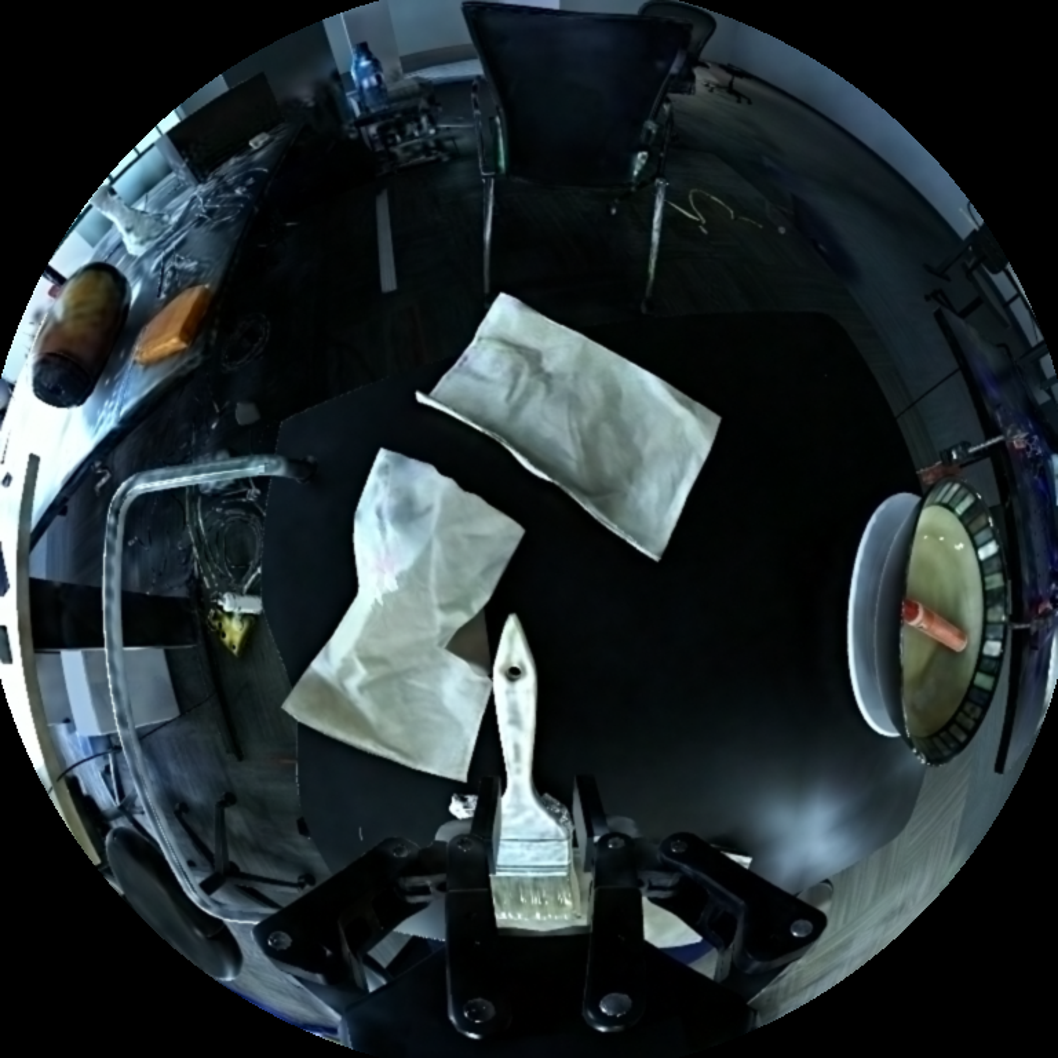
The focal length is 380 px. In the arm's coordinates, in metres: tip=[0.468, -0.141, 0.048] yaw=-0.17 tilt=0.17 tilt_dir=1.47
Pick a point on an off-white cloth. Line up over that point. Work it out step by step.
Off-white cloth: pixel (609, 409)
Where the gripper would land: (536, 748)
Gap right in the picture: about 0.042 m
Gap up in the picture: about 0.190 m
Picture right, in the arm's axes = (cos(yaw), sin(yaw)) = (cos(-0.17), sin(-0.17)) = (0.986, -0.169)
Picture up, in the arm's axes = (-sin(yaw), cos(yaw)) = (0.169, 0.986)
Move = gap right * picture right + gap up * picture up = 0.042 * (0.986, -0.169) + 0.190 * (0.169, 0.986) = (0.074, 0.180) m
Goal = tip + move = (0.468, -0.141) + (0.074, 0.180) = (0.542, 0.039) m
Distance to move = sqrt(0.074^2 + 0.180^2) = 0.195 m
Lined up before the move (within 0.02 m)? 0.195 >= 0.02, so no
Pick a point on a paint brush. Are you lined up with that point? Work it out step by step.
Paint brush: pixel (544, 885)
Where the gripper would land: (536, 748)
Gap right in the picture: about 0.005 m
Gap up in the picture: about -0.089 m
Picture right, in the arm's axes = (cos(yaw), sin(yaw)) = (cos(-0.17), sin(-0.17)) = (0.986, -0.169)
Picture up, in the arm's axes = (-sin(yaw), cos(yaw)) = (0.169, 0.986)
Move = gap right * picture right + gap up * picture up = 0.005 * (0.986, -0.169) + (-0.089) * (0.169, 0.986) = (-0.010, -0.089) m
Goal = tip + move = (0.468, -0.141) + (-0.010, -0.089) = (0.458, -0.230) m
Distance to move = sqrt((-0.010)^2 + (-0.089)^2) = 0.090 m
Lined up (within 0.02 m)? 0.090 >= 0.02, so no
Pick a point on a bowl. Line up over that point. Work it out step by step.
Bowl: pixel (951, 571)
Where the gripper would land: (536, 748)
Gap right in the picture: about 0.344 m
Gap up in the picture: about 0.080 m
Picture right, in the arm's axes = (cos(yaw), sin(yaw)) = (cos(-0.17), sin(-0.17)) = (0.986, -0.169)
Picture up, in the arm's axes = (-sin(yaw), cos(yaw)) = (0.169, 0.986)
Move = gap right * picture right + gap up * picture up = 0.344 * (0.986, -0.169) + 0.080 * (0.169, 0.986) = (0.353, 0.021) m
Goal = tip + move = (0.468, -0.141) + (0.353, 0.021) = (0.821, -0.120) m
Distance to move = sqrt(0.353^2 + 0.021^2) = 0.354 m
Lined up before the move (within 0.02 m)? 0.354 >= 0.02, so no
